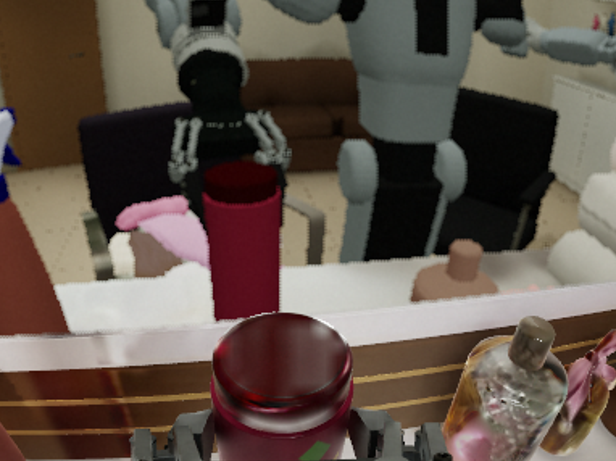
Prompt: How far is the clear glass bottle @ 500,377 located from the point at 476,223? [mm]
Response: 105mm

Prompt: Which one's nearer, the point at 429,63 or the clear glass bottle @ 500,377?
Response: the point at 429,63

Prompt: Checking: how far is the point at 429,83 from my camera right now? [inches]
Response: 10.2in

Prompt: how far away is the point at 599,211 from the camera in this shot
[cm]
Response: 33.1cm

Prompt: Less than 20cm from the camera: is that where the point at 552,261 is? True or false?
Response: false

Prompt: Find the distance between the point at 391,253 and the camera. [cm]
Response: 30.7cm

